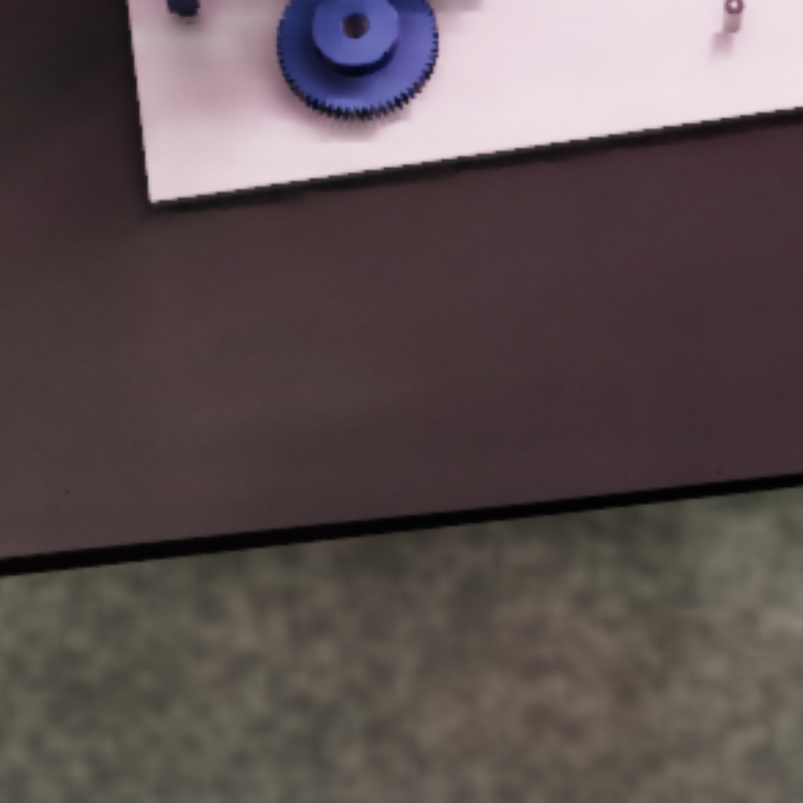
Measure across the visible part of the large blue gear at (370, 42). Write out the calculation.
Physical span ≈ 6.2 cm
Edges: (277, 42), (437, 42)
Apparent span = 437 - 277 = 160 px
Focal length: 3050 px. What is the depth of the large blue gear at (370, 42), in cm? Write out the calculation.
Distance from the camera = focal length · physical span / apparent span = 3050 · 6.2 / 160 = 118.2 cm
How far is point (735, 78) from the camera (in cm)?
115.9
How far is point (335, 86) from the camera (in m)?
1.164
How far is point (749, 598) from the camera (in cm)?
190.6
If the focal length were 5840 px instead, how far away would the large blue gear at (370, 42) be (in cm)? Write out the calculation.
Distance from the camera = focal length · physical span / apparent span = 5840 · 6.2 / 160 = 226.3 cm
